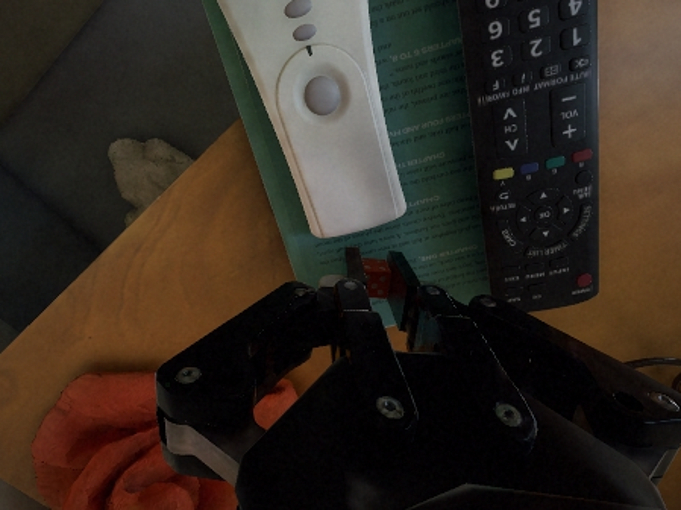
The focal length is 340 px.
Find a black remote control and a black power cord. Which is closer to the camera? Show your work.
Black remote control: at (510, 9), depth ≈ 12.9 cm
Black power cord: at (662, 362), depth ≈ 20.2 cm
Compare the depths: 12.9 < 20.2
Closer: black remote control
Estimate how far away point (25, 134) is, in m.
0.418
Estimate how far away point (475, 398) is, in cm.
7.5
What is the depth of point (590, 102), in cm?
13.8
